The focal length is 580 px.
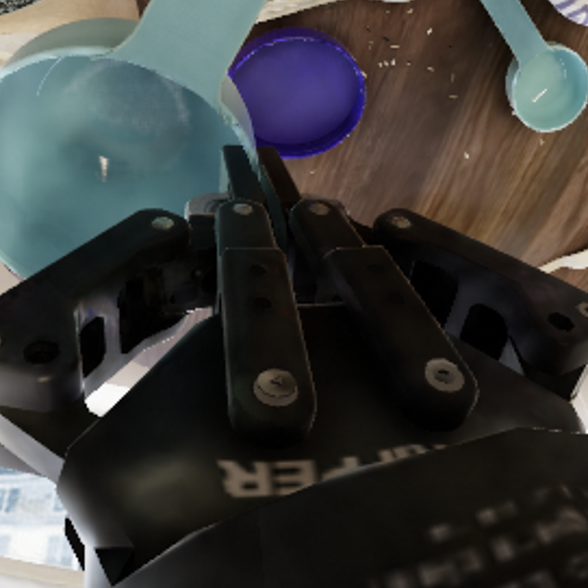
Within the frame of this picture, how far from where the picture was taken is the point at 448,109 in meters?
0.395

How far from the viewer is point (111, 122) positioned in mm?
193

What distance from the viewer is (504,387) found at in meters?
0.094

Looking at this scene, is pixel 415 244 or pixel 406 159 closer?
pixel 415 244

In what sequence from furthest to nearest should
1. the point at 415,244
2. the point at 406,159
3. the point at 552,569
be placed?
the point at 406,159 → the point at 415,244 → the point at 552,569

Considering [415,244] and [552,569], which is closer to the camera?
[552,569]

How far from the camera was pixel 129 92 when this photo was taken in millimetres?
185

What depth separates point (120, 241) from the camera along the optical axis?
0.110 metres

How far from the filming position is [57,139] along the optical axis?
0.190 m

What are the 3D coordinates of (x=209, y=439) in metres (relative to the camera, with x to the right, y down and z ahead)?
(-0.011, 0.020, 0.077)

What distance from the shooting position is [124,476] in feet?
0.229

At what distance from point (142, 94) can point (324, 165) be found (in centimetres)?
25.0

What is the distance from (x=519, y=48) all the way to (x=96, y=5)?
26.0 cm

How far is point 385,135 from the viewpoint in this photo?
407 millimetres

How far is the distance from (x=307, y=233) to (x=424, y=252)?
0.026 m

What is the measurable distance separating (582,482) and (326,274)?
0.073 meters

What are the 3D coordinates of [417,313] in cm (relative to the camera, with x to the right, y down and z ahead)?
(2.1, 0.4, 9.6)
